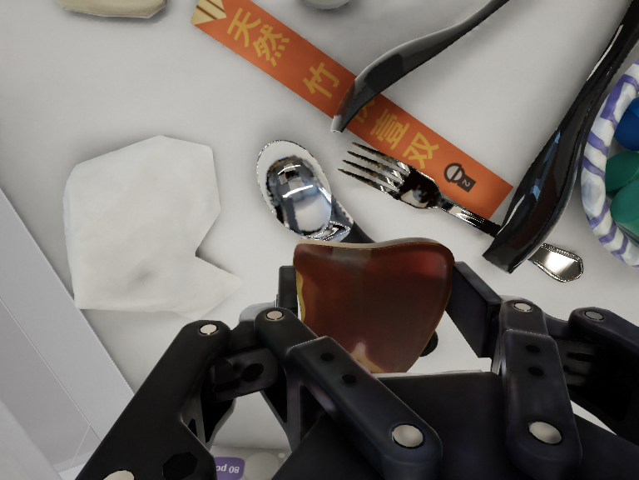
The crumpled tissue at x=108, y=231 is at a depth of 8.5 inches.
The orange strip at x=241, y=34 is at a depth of 9.2 inches.
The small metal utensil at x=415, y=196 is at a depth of 10.5 inches.
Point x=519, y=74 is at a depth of 9.9 inches.
